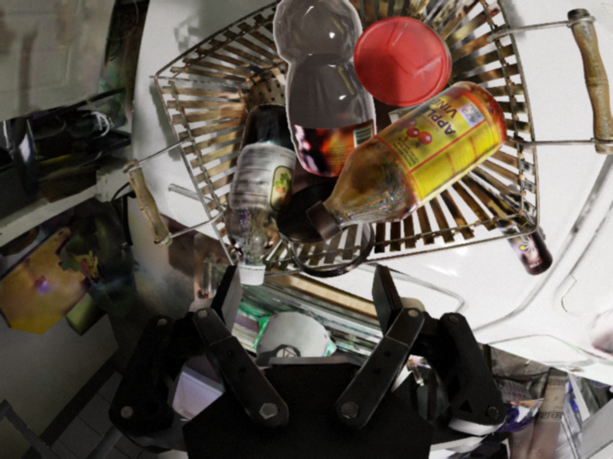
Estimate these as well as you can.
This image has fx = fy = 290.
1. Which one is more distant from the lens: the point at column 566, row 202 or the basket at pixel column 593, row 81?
The point at column 566, row 202.
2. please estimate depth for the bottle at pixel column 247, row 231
27.6 cm.
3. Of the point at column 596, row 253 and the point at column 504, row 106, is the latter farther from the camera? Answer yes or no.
No.
